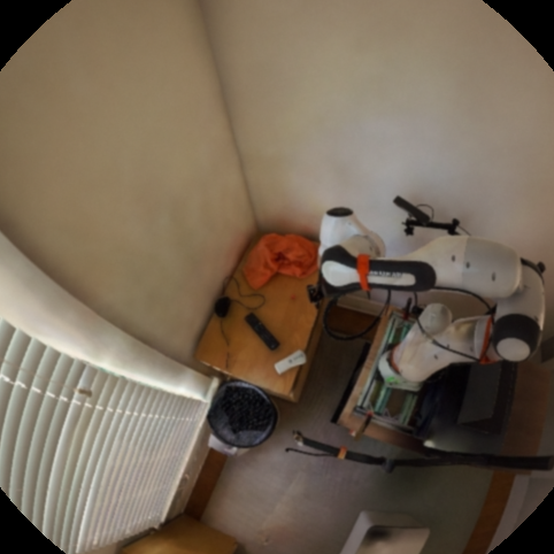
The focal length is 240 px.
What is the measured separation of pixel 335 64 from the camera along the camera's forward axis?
1.852 ft

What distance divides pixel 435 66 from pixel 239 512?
8.290ft

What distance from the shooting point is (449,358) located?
45.5cm

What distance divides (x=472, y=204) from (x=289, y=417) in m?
1.665

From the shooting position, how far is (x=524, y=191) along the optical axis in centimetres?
55.4

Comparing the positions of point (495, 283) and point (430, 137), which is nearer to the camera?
point (495, 283)

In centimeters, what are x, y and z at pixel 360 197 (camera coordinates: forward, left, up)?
(101.4, -38.4, 36.9)

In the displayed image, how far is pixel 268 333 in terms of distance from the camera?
1.017 metres

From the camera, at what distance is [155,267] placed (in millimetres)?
742

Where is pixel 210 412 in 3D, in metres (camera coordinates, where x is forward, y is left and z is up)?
(1.193, 0.383, -0.781)

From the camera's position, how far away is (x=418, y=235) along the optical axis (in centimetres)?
103.7

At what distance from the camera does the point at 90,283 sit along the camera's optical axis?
0.502 m

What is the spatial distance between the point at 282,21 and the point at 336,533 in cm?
267.1

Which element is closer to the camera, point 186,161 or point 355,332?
point 186,161

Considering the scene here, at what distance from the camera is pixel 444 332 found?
480 mm

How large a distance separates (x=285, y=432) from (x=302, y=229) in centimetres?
135.4

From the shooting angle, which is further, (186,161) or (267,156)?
(267,156)
